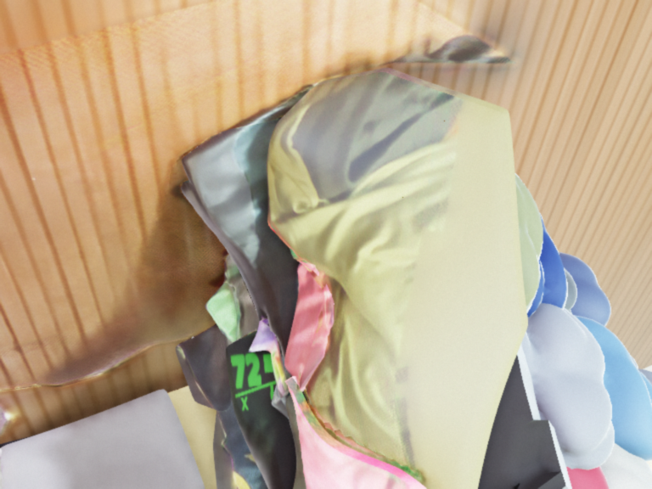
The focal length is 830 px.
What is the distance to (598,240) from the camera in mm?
1449

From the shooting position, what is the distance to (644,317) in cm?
184.6

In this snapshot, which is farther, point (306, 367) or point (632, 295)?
point (632, 295)

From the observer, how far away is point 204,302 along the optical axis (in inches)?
42.33

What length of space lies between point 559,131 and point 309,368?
1.825 feet

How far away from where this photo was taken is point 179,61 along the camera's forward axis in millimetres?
772

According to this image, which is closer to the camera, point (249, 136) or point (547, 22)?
point (249, 136)

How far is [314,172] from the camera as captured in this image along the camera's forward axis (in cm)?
83.5

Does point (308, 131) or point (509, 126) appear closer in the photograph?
point (308, 131)

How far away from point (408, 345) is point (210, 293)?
369mm

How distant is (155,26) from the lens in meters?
0.733

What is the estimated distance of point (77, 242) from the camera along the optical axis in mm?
892

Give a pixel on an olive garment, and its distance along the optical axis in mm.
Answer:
(378, 145), 850 mm

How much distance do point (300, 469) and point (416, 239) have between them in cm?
26.2

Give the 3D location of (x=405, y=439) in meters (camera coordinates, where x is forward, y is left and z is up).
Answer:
(0.755, -0.072, -0.177)

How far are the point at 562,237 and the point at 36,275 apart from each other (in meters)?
0.852

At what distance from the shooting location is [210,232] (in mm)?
975

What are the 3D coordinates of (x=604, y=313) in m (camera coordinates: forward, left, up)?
(1.169, -0.391, -0.097)
